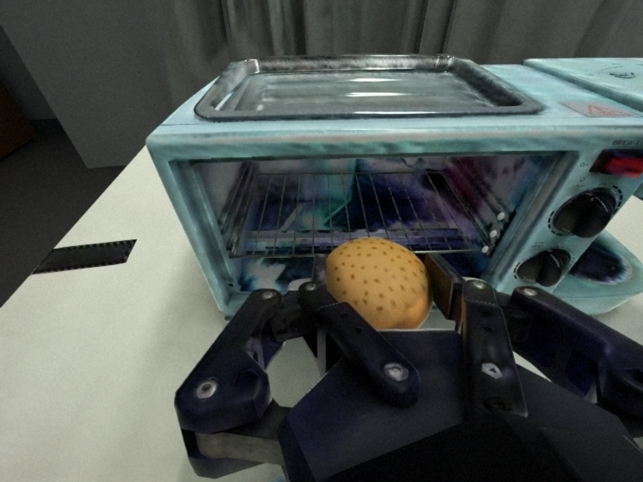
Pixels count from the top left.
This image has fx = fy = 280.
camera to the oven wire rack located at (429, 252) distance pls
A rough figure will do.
25 cm, roughly.
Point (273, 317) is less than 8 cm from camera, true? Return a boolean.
False
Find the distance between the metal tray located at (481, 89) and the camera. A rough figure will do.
23 cm from the camera.
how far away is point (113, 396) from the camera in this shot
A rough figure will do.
Maybe 25 cm.
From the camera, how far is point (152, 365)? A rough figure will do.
About 27 cm from the camera.
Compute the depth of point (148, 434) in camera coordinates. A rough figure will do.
Looks like 22 cm.
